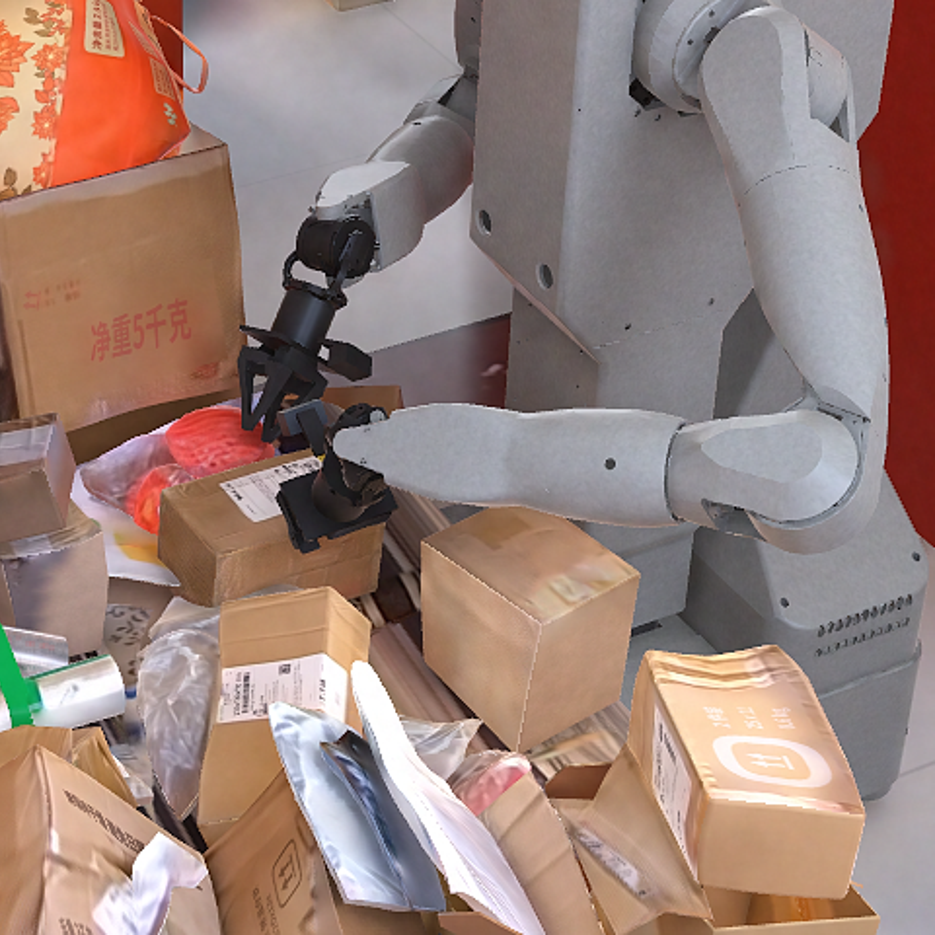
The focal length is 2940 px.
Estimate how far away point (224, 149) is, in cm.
312.6
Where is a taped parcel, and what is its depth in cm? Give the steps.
Location: (752, 822)
Opposite edges: (664, 812), (833, 733)
Size in pixels = √((833 − 664)² + (812 − 733)²) = 187 px
True size ≈ 15.0 cm
Distance = focal length × true size / size in pixels = 2940 × 15.0 / 187 = 235.8 cm
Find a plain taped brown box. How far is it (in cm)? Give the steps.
Location: (493, 630)
Opposite edges: (423, 630), (630, 630)
Size in pixels = 630 − 423 = 207 px
True size ≈ 21.2 cm
Distance = focal length × true size / size in pixels = 2940 × 21.2 / 207 = 301.1 cm
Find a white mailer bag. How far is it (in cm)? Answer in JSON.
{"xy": [478, 860], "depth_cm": 244.0}
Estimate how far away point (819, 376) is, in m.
2.580
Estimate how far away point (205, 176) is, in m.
3.125
